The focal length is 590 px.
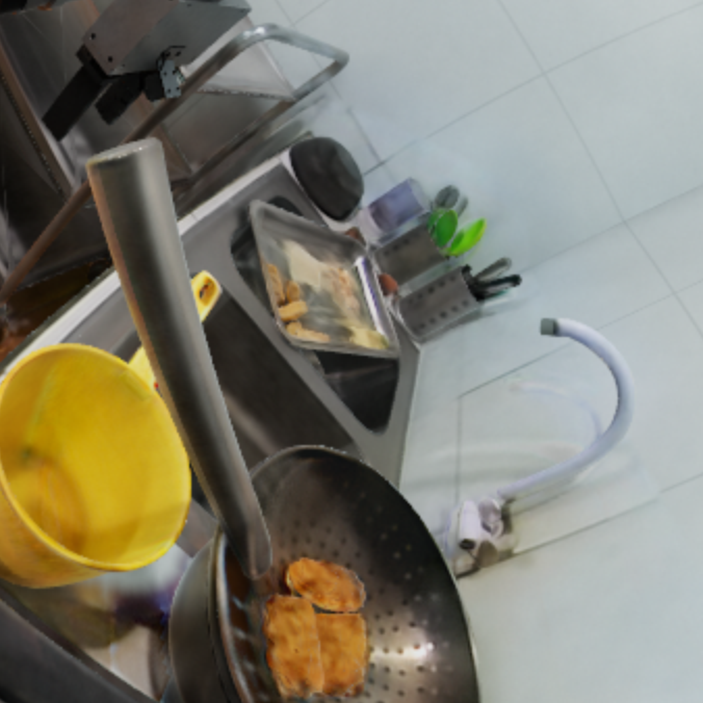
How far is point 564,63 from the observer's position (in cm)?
109.6

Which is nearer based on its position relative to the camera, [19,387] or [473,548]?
[19,387]

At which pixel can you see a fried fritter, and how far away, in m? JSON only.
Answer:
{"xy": [344, 645], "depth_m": 0.435}

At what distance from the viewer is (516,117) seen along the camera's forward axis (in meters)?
1.172

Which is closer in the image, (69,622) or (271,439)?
(69,622)

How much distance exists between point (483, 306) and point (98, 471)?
99.0 cm

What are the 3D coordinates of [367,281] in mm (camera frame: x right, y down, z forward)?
(28, -135, 1135)

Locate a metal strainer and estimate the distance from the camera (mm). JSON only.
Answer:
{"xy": [288, 521], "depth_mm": 457}

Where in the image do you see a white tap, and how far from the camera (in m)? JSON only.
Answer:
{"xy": [581, 460], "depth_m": 0.623}

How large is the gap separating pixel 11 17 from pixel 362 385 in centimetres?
110.9

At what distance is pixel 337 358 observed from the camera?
3.796 ft

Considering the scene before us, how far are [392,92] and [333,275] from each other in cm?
48.2

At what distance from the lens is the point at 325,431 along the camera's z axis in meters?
0.852

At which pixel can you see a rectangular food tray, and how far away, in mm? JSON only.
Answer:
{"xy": [308, 254], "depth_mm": 1017}

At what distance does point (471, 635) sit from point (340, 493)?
0.645 feet

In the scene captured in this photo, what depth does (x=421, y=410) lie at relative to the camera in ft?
3.500

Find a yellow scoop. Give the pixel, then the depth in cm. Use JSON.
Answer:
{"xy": [57, 450], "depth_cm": 43.2}

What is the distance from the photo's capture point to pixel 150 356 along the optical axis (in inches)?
10.24

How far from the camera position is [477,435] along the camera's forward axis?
2.902 ft

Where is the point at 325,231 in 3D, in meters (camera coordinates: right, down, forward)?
(-0.051, -0.217, 1.059)

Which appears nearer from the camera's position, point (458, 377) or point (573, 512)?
point (573, 512)

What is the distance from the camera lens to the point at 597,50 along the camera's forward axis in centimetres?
106.3
